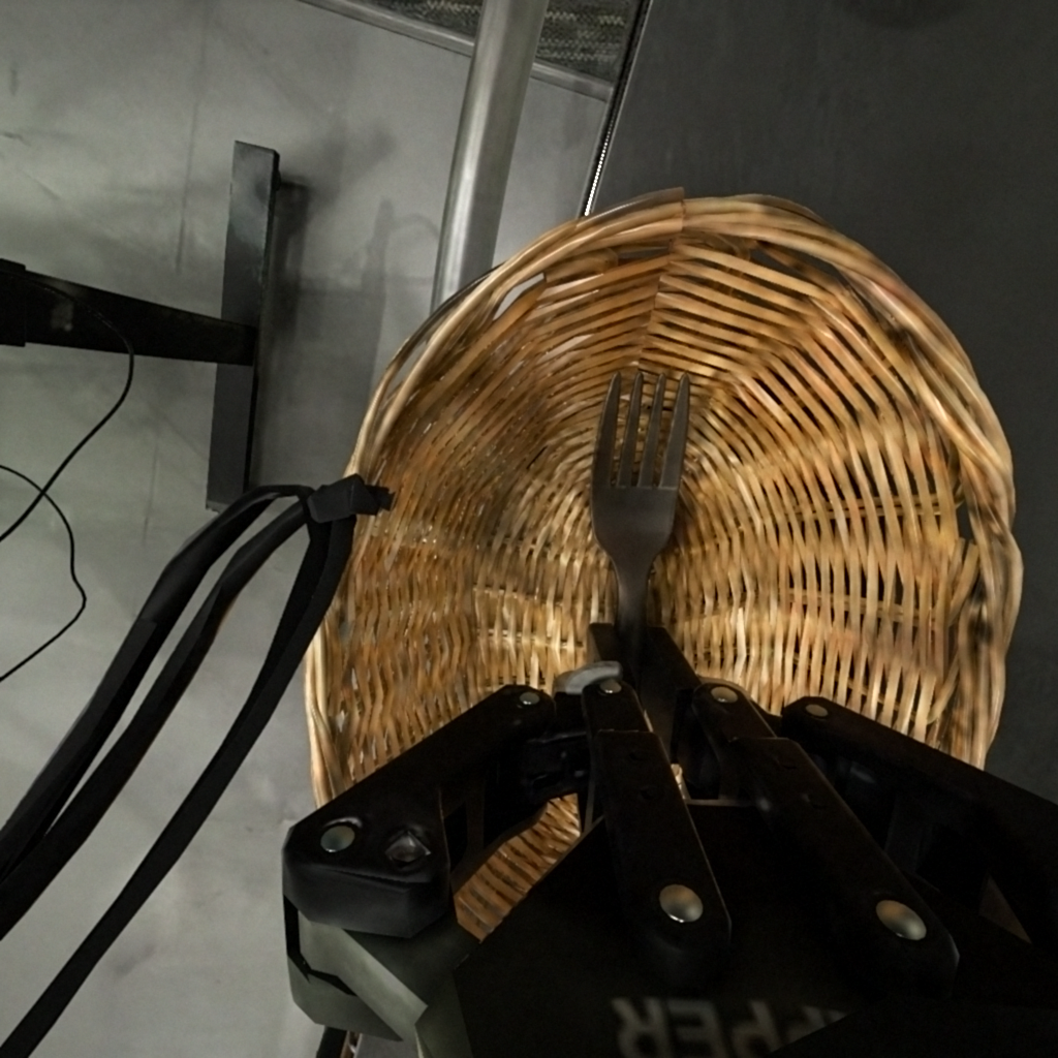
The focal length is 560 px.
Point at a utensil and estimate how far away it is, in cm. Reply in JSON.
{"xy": [635, 548], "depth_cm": 16.1}
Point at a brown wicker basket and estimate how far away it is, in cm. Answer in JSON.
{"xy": [501, 417], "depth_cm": 13.9}
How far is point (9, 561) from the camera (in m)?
1.07
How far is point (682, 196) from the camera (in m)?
0.10
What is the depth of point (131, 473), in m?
1.03
